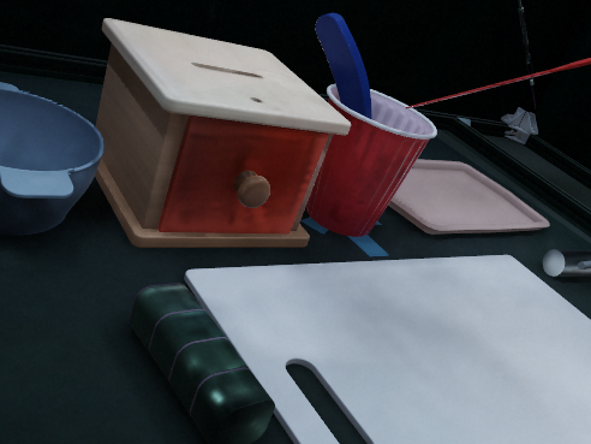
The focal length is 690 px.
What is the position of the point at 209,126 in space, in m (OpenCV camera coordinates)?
(-0.056, -0.063, 0.467)

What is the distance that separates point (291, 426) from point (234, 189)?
0.633ft

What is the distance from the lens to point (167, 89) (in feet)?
1.481

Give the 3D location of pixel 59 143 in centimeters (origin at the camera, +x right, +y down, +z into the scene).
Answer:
(-17.1, -5.6, 51.9)

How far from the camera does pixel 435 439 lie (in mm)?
401

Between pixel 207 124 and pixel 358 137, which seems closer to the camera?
pixel 207 124

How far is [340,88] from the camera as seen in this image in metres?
0.603

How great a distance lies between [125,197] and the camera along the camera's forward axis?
0.521 meters

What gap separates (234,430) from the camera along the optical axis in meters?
0.344

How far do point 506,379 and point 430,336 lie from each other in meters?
0.062

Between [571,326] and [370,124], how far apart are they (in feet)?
0.824

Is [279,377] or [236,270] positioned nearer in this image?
[279,377]

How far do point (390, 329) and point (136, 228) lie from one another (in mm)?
193

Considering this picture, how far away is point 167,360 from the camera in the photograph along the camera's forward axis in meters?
0.374

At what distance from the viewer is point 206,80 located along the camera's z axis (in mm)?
495

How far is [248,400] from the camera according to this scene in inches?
13.48

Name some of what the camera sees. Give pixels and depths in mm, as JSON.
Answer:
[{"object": "dark green block", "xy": [215, 383], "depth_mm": 347}, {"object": "red utensil", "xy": [573, 65], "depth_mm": 492}, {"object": "blue utensil", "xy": [341, 69], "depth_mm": 596}, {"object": "wooden box", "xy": [162, 107], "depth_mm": 446}]

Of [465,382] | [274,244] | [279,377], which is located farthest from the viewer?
[274,244]
